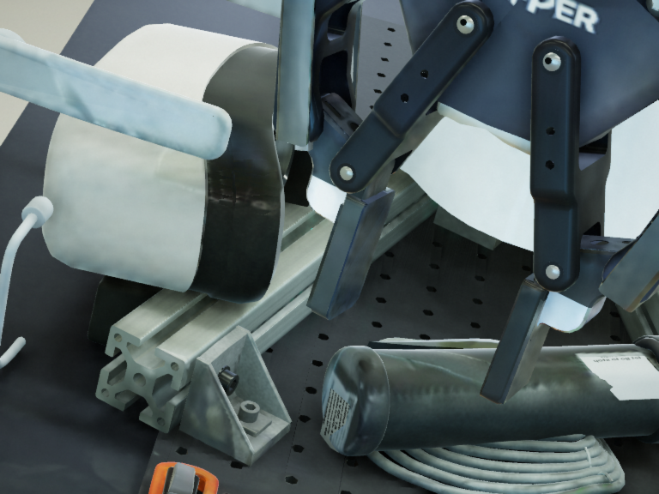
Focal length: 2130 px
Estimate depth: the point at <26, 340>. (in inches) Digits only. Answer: 39.9
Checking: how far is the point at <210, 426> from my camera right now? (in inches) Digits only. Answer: 37.4
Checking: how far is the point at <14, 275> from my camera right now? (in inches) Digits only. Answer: 41.8
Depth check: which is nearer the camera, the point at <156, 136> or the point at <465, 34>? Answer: point at <465, 34>
